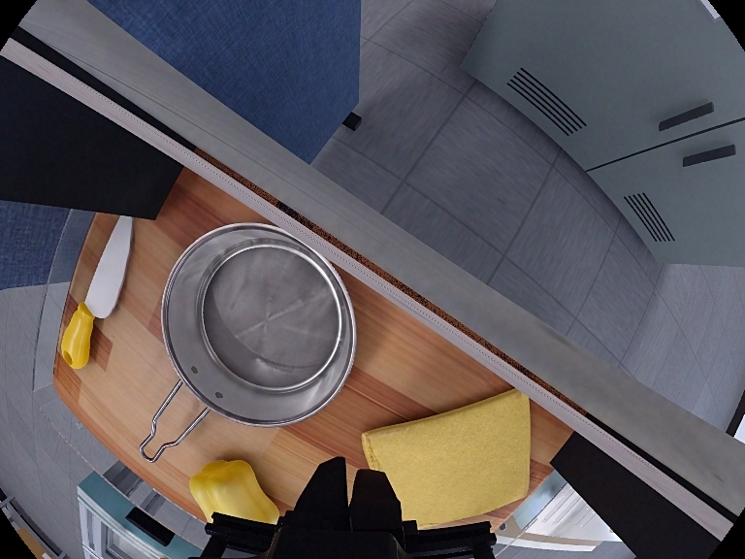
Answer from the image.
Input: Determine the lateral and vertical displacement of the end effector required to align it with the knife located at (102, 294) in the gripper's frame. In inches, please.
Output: left by 6.7 in, up by 3.1 in
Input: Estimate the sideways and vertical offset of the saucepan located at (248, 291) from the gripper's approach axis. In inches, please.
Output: left by 2.3 in, up by 3.2 in
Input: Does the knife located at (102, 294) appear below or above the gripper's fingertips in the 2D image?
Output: above
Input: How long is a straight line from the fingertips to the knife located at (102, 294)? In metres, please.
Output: 0.189 m
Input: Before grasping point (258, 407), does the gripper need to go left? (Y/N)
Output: Y
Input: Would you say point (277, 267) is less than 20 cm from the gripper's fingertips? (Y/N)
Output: Y
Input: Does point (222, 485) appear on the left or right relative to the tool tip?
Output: left
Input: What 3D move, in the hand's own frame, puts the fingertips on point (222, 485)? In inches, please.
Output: left by 3.0 in, down by 1.1 in, forward by 0.4 in
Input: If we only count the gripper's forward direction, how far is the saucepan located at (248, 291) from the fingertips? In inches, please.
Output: 1.7 in
